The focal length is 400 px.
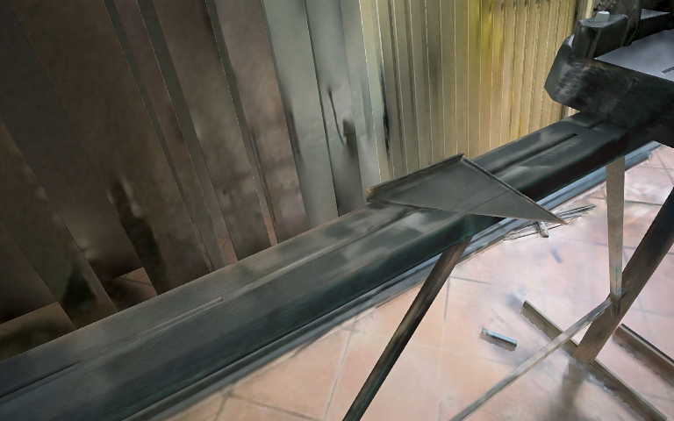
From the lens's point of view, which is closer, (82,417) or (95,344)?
(82,417)

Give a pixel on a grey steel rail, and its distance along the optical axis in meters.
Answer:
(174, 322), 0.279 meters

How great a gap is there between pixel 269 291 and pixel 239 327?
0.03 m

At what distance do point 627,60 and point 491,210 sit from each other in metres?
0.26

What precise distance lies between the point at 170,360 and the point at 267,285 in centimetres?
8.0

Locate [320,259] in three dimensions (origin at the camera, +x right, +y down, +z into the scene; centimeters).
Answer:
(-1.3, 3.8, 31.4)

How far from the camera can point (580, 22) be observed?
45.7 cm

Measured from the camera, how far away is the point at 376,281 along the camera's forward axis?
12.71 inches

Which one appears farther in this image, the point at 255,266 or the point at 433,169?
the point at 433,169

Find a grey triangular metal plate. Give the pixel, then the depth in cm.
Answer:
(455, 181), 38.0 cm

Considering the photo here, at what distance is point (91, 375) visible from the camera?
0.817 feet

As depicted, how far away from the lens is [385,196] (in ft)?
1.19

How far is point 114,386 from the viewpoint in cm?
24.2

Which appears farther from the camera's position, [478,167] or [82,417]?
[478,167]

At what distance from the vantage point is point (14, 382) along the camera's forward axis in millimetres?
250

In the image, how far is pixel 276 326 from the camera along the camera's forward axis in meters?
0.29

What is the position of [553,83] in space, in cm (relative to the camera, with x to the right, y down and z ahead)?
(26.6, -15.6, 49.1)

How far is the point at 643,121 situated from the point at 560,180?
110 mm

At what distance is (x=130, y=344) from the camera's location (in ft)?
0.87
